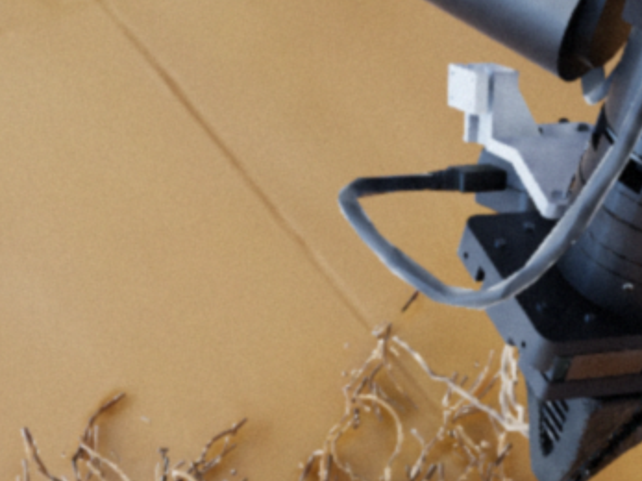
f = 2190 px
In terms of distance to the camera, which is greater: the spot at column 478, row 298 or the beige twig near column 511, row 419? The beige twig near column 511, row 419 is more distant.
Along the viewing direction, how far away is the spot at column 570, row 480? About 77.0cm from the camera.
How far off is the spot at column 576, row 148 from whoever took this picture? I'd say 76.2cm.
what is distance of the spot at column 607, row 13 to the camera Approximately 68.0cm.
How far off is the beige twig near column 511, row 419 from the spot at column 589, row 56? Best guess: 16.9cm.
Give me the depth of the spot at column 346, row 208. I'd estimate 71.1cm.
